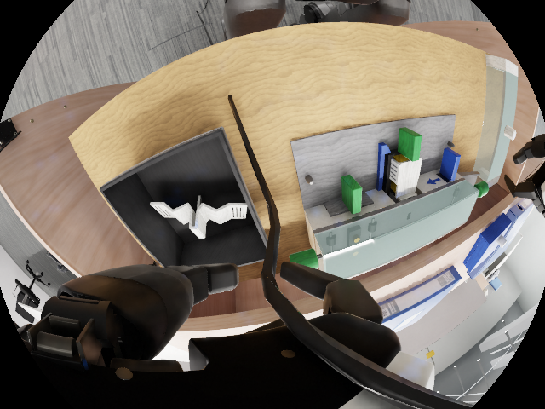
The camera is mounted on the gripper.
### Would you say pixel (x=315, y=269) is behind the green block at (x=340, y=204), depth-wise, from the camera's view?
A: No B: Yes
A: No

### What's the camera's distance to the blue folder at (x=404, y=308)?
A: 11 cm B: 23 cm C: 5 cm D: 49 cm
B: 23 cm

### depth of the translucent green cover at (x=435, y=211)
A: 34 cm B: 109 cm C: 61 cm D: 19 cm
D: 19 cm

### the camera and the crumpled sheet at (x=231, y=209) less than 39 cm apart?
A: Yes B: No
A: Yes

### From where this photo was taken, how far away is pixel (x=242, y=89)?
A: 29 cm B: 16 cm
B: 16 cm

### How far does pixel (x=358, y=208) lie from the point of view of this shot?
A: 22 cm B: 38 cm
A: 22 cm

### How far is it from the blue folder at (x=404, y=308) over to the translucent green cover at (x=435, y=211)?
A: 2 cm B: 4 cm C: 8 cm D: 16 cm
D: 16 cm

